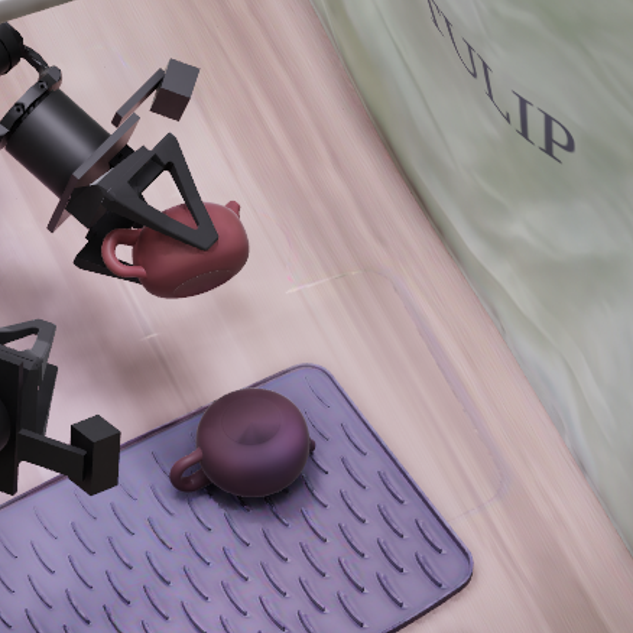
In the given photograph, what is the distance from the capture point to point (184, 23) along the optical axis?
132.21 inches

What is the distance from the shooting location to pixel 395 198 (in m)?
3.246

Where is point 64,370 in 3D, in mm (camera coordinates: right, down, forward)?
(-184, 40, 3143)

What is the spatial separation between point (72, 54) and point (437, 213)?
0.330m

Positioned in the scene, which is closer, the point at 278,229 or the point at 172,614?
the point at 172,614

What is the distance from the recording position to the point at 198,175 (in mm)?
3261

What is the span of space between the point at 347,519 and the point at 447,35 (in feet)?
1.153

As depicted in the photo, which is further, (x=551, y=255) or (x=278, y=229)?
(x=278, y=229)

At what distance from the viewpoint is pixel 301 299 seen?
3.185m

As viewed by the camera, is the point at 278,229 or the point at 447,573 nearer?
the point at 447,573

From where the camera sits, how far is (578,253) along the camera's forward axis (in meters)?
2.995

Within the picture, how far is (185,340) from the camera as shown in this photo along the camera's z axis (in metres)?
3.161

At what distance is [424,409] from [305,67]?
344 millimetres

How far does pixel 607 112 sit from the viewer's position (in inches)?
111.65

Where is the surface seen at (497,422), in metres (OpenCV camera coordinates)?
(0.131, 0.077, 3.113)

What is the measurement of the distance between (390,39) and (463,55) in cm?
18.6

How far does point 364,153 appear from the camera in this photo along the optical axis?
3.274 metres

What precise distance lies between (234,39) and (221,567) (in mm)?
504

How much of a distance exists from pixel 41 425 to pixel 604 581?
448mm

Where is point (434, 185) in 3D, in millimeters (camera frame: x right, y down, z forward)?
(87, -97, 3197)

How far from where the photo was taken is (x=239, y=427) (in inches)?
119.56
